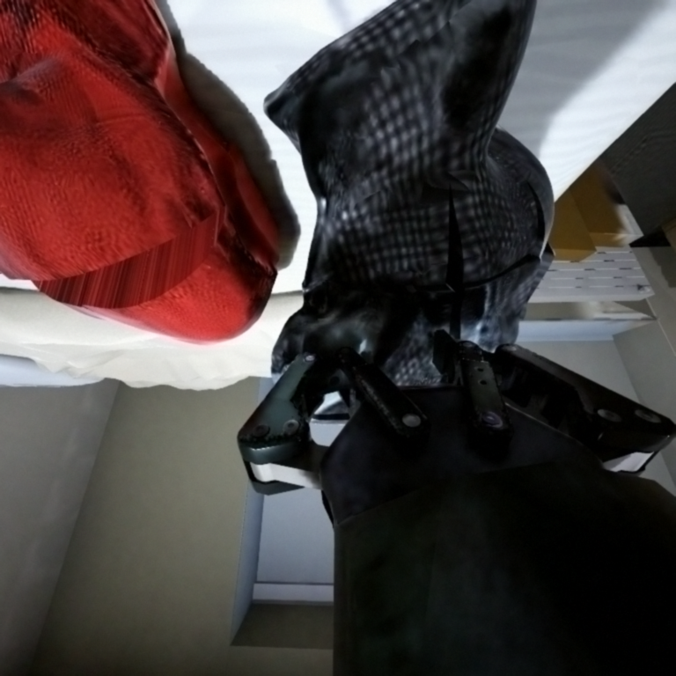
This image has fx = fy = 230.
Q: What's the camera depth reading for pixel (x=309, y=212)?
A: About 311 mm
Q: Which is at a greater distance from the camera, pixel (x=513, y=339) or pixel (x=378, y=309)?
A: Pixel (x=513, y=339)
Q: Could you estimate how far pixel (x=109, y=212) is from the camera?
A: About 140 mm
Q: Need to know the nearer one: pixel (x=207, y=53) or pixel (x=424, y=174).
A: Pixel (x=424, y=174)
Q: What's the z-distance of pixel (x=189, y=512) from the camera?
A: About 1443 mm
Q: Distance of pixel (x=207, y=53) relative to pixel (x=309, y=212)?
A: About 155 mm
